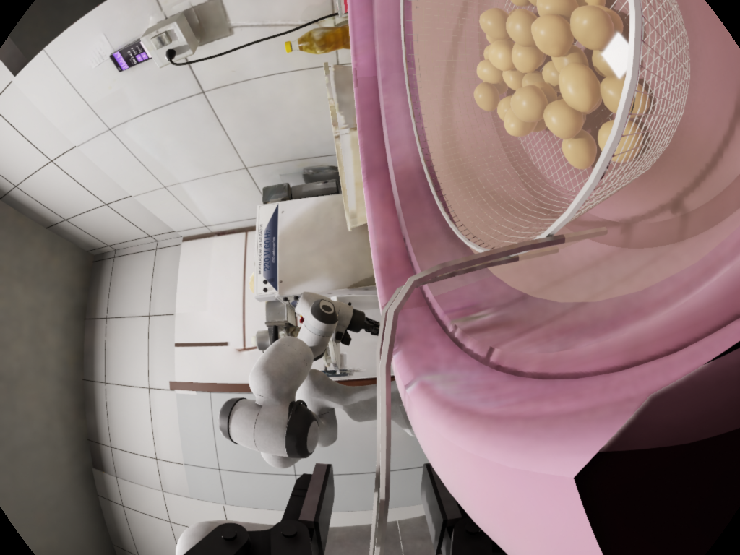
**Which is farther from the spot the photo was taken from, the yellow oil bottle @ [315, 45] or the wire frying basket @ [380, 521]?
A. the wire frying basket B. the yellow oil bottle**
B

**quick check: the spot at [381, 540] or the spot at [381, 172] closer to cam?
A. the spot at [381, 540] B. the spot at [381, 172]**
A

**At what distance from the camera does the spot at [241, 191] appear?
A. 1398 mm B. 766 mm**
A

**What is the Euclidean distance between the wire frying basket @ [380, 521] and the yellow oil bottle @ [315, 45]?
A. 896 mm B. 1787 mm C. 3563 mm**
A

